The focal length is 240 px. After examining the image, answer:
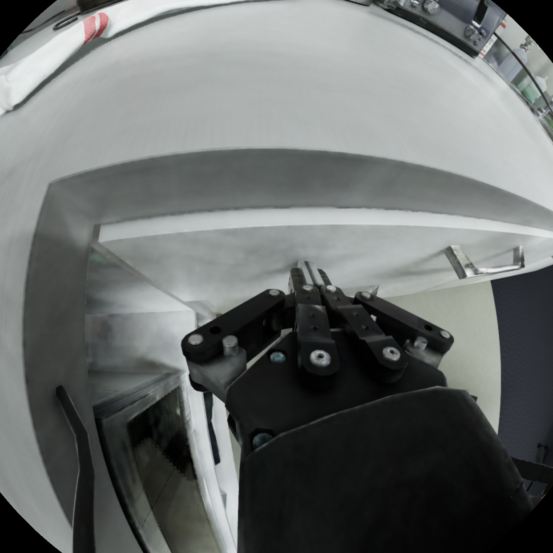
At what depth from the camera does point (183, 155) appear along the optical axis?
6.6 cm

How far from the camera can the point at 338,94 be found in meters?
0.083

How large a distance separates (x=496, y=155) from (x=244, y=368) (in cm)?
20.0

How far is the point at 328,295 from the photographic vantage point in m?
0.122

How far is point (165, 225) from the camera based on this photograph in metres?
0.100

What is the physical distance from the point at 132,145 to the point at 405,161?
0.100 meters

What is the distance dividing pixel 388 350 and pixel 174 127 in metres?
0.106

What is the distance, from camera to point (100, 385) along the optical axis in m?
0.244

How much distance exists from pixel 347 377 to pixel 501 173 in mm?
154

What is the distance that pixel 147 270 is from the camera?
14.5 cm

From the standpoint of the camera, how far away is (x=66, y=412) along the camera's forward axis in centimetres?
5.0

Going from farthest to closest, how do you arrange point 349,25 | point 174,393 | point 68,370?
point 174,393 → point 349,25 → point 68,370

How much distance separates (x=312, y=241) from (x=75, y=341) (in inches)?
4.99

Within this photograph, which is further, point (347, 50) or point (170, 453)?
point (170, 453)

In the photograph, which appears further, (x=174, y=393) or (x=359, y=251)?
(x=174, y=393)

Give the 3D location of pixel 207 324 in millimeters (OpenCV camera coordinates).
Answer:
(-28, 19, 94)

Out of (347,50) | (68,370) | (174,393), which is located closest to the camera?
(68,370)

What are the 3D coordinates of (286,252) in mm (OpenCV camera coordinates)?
(6, -14, 145)

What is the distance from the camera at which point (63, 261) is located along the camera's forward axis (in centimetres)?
6.9

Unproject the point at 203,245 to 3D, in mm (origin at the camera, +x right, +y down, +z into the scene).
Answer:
(-38, -16, 119)

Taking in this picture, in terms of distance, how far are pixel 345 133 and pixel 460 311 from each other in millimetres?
1498

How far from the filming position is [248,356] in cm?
10.8
